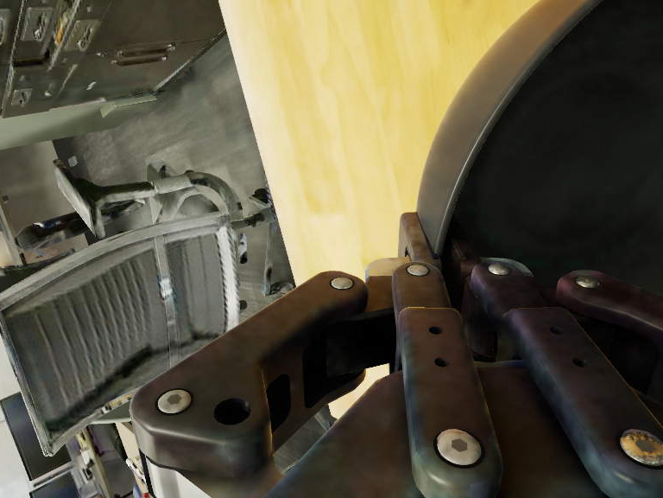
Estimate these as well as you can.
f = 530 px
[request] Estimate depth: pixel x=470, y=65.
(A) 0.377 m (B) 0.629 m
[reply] (A)
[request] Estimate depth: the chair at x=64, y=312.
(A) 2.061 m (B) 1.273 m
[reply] (B)
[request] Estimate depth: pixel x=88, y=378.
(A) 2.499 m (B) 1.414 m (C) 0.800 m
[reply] (B)
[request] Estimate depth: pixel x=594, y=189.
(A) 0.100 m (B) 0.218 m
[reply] (B)
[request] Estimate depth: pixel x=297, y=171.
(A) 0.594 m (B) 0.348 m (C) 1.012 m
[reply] (A)
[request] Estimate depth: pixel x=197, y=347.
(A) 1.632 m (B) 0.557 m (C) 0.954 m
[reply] (A)
